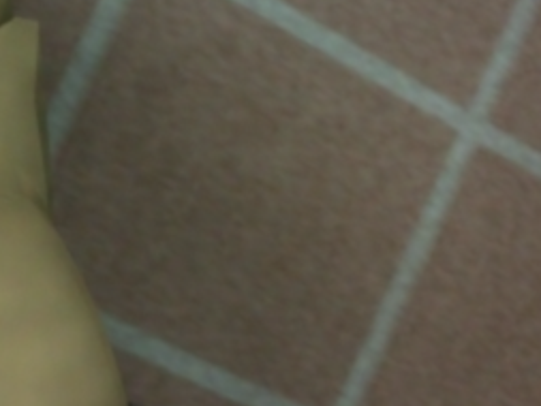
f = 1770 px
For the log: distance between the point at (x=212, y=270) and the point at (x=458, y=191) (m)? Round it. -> 0.03
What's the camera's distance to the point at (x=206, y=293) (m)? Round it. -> 0.19
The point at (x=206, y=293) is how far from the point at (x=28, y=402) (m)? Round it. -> 0.09
